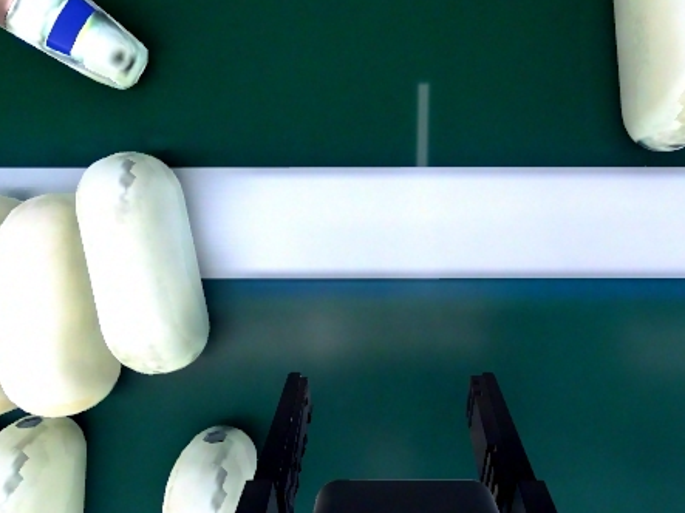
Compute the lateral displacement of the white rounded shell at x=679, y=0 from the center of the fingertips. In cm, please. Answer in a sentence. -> In the left-right direction, the white rounded shell at x=679, y=0 is displaced from the claw by 10.9 cm right.
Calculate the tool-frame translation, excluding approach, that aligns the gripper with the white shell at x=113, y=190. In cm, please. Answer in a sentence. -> It's 10.3 cm left and 4.4 cm up in the gripper's frame.
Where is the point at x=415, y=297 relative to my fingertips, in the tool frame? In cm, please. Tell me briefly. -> You'd move 1.3 cm right, 1.5 cm down and 7.3 cm forward.
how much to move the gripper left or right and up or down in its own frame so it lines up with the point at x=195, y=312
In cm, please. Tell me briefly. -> You'd move 8.3 cm left and 1.0 cm down.
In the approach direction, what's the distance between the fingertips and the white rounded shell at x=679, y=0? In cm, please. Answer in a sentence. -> The remaining forward travel before the fingers are even with the white rounded shell at x=679, y=0 is 9.4 cm.
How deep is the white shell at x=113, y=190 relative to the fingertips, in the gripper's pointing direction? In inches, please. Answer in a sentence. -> For the fingertips to be even with the white shell at x=113, y=190, the arm must advance 2.3 in.
